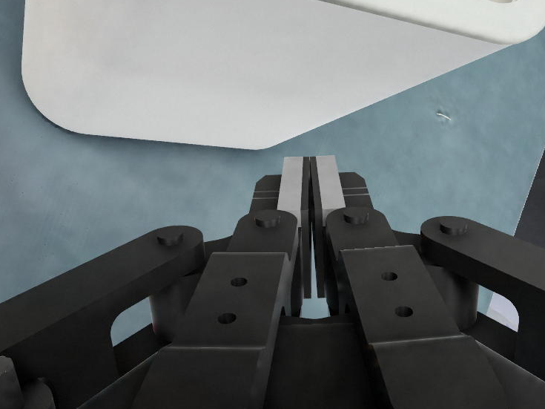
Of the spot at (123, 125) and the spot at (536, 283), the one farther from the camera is the spot at (123, 125).
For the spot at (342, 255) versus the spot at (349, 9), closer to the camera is the spot at (342, 255).
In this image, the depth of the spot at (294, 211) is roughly 12.3 cm.
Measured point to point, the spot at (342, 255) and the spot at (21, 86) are 20.3 cm apart.
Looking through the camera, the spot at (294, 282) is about 11.7 cm away.
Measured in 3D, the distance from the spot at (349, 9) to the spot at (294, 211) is 4.9 cm.
